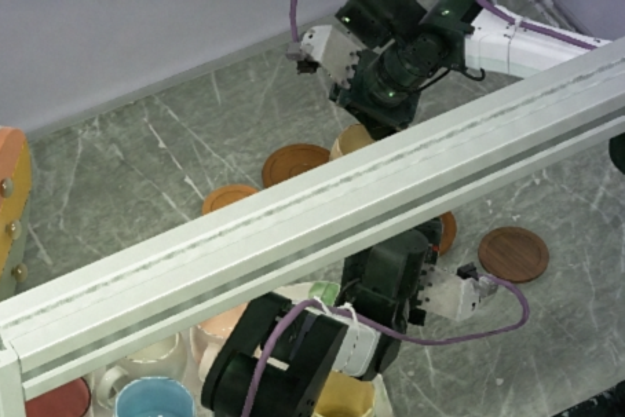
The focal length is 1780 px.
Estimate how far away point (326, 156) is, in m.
2.36
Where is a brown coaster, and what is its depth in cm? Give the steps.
Location: (525, 251)
Opposite edges: (480, 241), (547, 266)
Apparent size = sqrt((547 - 480)**2 + (266 - 241)**2) = 72 px
Actual size ~ 9.1 cm
Depth = focal length * actual size / apparent size = 1780 * 9.1 / 72 = 225.0 cm
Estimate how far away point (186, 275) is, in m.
0.96
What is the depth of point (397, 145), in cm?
102.6
